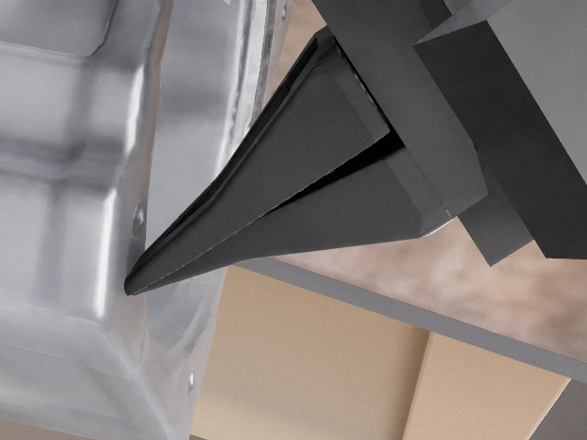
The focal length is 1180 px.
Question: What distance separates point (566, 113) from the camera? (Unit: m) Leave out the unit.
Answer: 0.171

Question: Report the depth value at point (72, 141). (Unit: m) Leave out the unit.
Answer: 0.266

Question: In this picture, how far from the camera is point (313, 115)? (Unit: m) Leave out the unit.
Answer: 0.242

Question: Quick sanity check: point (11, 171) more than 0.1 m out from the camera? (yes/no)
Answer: yes

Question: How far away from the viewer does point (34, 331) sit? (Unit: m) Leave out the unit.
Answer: 0.288

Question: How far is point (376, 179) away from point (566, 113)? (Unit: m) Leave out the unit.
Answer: 0.079

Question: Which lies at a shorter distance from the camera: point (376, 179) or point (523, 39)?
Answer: point (523, 39)

